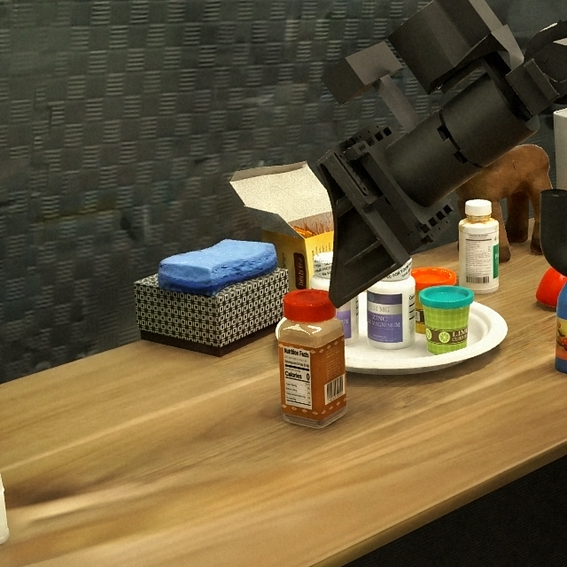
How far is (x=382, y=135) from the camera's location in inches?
42.03

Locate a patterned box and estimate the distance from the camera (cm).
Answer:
(161, 339), 134.7 cm

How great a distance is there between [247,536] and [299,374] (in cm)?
19.9

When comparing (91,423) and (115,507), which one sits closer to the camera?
(115,507)

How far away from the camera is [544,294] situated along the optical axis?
139.7cm

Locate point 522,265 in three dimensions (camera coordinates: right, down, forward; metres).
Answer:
(0.268, -0.020, 1.556)

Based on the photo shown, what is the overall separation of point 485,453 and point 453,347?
0.709 feet

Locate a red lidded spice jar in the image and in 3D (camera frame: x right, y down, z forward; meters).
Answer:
(302, 342), at (0.015, 0.047, 1.116)

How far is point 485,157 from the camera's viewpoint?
1017 mm

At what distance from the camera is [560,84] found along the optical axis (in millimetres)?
959

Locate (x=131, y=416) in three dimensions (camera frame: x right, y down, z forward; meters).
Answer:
(-0.129, 0.113, 1.177)

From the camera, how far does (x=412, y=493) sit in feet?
3.325

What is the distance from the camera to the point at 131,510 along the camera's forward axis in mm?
1006

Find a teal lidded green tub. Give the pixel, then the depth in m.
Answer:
[452,330], 1.274 m

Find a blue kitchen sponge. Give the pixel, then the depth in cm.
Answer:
[201,274], 128.9 cm

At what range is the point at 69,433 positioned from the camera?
1148 mm

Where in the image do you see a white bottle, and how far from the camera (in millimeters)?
[477,272], 1449 millimeters

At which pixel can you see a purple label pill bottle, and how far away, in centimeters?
(382,314), 129.2 centimeters

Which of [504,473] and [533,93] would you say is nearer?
[533,93]

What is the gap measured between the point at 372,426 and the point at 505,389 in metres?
0.139

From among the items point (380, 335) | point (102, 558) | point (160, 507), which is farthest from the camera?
point (380, 335)

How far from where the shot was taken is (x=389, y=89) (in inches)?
41.04

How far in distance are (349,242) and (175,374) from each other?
0.283 meters
